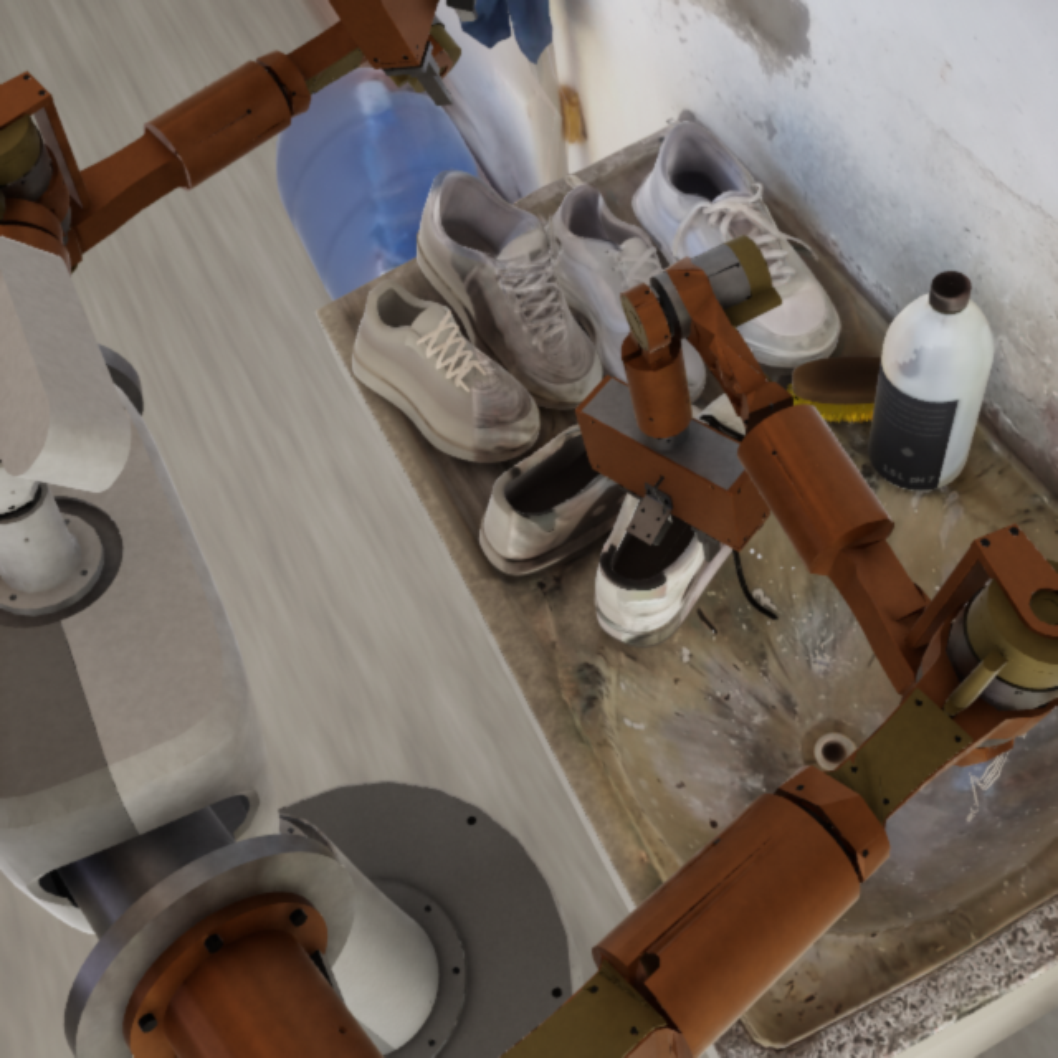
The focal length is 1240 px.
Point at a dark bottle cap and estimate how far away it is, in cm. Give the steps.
Position in the image: (956, 286)
Endpoints: (929, 291), (970, 291)
Apparent size = 970 - 929 = 41 px
Actual size ≈ 3.2 cm
Distance from the camera = focal length · actual size / apparent size = 1240 · 3.2 / 41 = 96.8 cm
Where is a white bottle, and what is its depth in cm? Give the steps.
Position in the image: (936, 448)
Endpoints: (877, 384), (981, 401)
Apparent size = √((981 - 877)² + (401 - 384)²) = 105 px
Actual size ≈ 9.0 cm
Distance from the camera = focal length · actual size / apparent size = 1240 · 9.0 / 105 = 106.3 cm
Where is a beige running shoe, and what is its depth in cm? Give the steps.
Position in the image: (478, 392)
Endpoints: (365, 310), (524, 451)
Apparent size = √((524 - 365)² + (451 - 310)²) = 213 px
Actual size ≈ 21.8 cm
Distance from the camera = focal length · actual size / apparent size = 1240 · 21.8 / 213 = 126.9 cm
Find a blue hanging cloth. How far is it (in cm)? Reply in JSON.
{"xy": [524, 27], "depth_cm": 165.0}
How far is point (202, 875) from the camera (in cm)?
62.7
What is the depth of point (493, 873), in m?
1.610
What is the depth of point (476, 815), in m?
1.653
